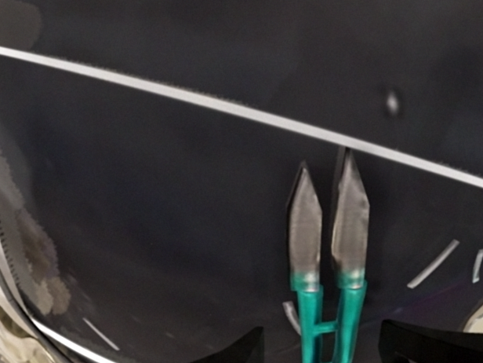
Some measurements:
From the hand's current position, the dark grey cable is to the left.
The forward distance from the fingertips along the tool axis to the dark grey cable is 0.014m.
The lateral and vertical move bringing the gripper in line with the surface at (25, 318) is 0.178m to the left and 0.039m down.
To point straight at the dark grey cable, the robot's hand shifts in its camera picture down.
